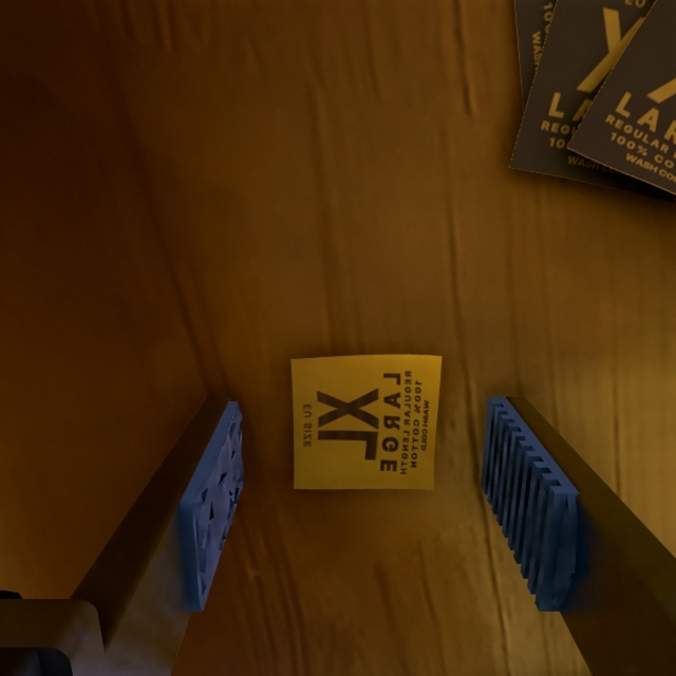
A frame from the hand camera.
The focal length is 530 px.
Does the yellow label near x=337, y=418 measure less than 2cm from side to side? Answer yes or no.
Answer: no
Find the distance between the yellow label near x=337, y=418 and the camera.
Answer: It's roughly 5.5in from the lens.
